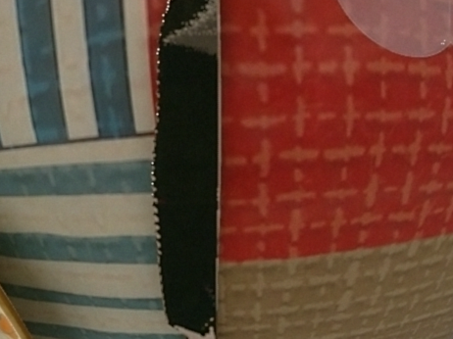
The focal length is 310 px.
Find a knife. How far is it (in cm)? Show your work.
Pixel: (173, 153)
Edge pixels: (152, 190), (220, 190)
Apparent size = 220 - 152 = 68 px
Physical size ≈ 1.9 cm
Depth = focal length × physical size / apparent size = 310 × 1.9 / 68 = 8.7 cm
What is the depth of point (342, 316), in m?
0.115
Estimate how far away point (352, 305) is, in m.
0.112
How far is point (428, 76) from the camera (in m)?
0.076
